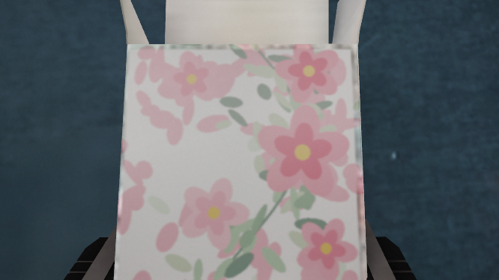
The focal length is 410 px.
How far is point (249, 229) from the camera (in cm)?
9.5
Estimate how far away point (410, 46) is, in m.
0.252
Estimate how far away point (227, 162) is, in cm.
9.7
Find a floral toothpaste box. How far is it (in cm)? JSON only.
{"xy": [258, 159], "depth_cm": 9.7}
